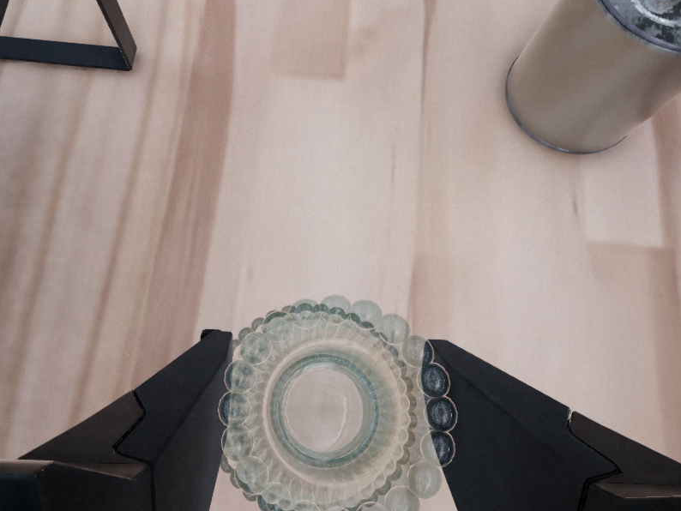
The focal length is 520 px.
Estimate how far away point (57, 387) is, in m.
0.263
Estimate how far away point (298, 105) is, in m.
0.308
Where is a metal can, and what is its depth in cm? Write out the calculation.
Location: (570, 80)
Opposite edges: (546, 15), (671, 100)
Size in the image = √((671 − 546)² + (100 − 15)²) = 151 px
Real size ≈ 7.1 cm
Distance from the camera = focal length × real size ÷ size in the image = 520 × 7.1 ÷ 151 = 24.5 cm
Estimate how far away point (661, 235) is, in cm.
28.1
